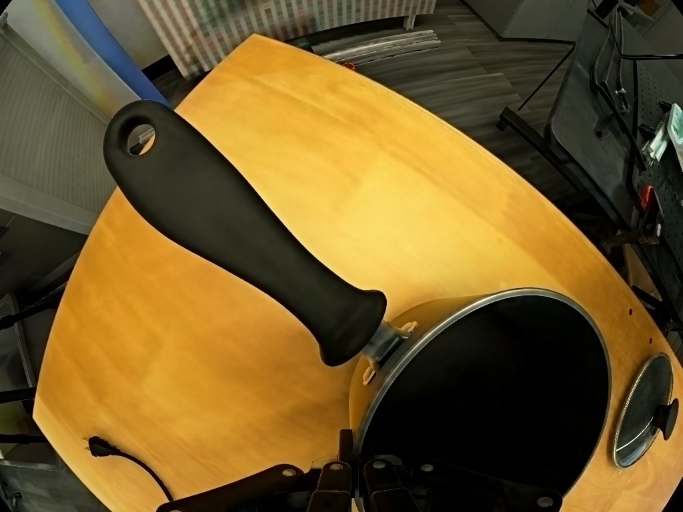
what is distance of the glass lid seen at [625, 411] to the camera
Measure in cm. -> 18.4
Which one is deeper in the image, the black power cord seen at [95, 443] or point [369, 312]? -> black power cord seen at [95, 443]
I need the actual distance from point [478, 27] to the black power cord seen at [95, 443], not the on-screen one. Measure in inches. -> 82.1
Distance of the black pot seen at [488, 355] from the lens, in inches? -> 8.2
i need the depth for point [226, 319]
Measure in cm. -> 21.4
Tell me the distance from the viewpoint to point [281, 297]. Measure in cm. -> 10.5
